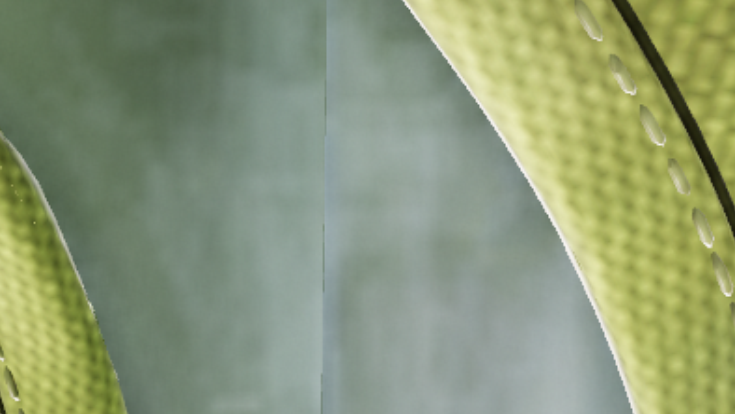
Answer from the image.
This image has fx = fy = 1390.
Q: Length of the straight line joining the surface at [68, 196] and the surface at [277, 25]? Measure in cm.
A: 1.9 centimetres
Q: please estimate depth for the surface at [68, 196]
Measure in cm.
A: 9.8 centimetres
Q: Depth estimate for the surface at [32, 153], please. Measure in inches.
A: 3.9 inches
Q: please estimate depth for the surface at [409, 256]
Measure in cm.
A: 9.8 centimetres
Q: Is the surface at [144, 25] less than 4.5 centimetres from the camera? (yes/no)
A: no
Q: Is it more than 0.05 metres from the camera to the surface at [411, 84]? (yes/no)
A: yes
